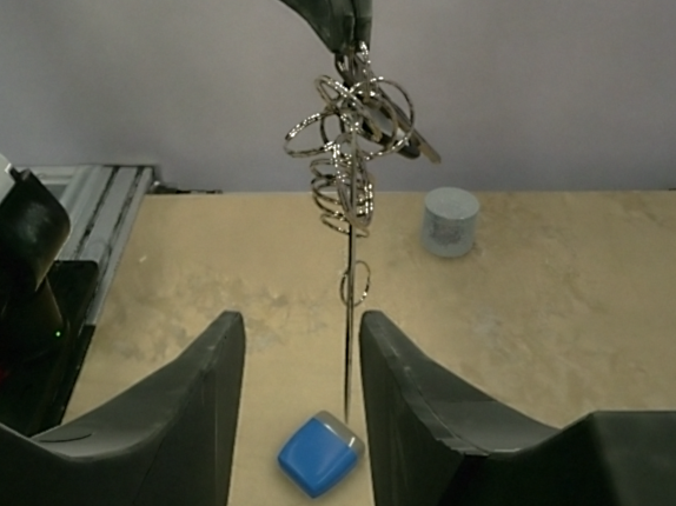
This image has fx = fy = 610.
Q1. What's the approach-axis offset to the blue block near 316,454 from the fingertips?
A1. 8.4 cm

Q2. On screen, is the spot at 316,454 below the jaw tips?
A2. yes

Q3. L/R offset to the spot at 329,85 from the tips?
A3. right by 0.7 cm

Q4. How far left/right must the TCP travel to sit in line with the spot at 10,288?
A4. left by 21.9 cm

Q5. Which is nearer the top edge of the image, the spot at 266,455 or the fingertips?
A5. the fingertips

